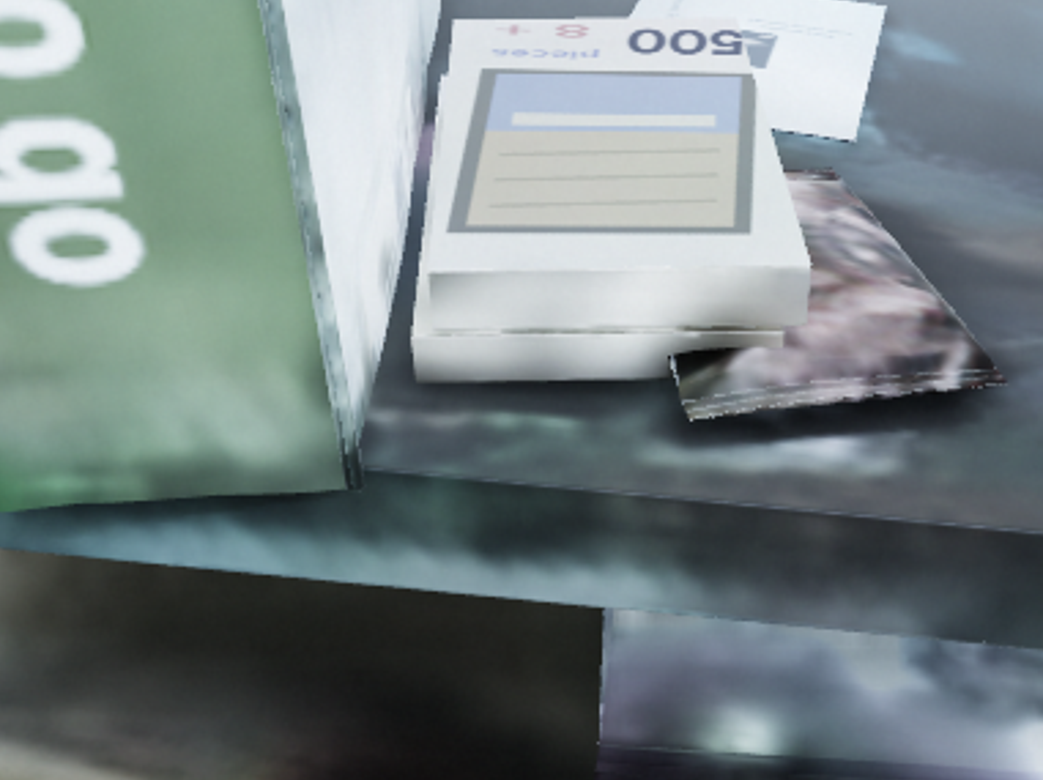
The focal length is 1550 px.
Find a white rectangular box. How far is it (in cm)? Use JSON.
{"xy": [652, 187], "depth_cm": 55.3}
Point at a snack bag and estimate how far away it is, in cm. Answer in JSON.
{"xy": [880, 351], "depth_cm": 53.5}
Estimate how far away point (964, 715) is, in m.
0.711
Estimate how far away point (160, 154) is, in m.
0.428
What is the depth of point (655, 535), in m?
0.503
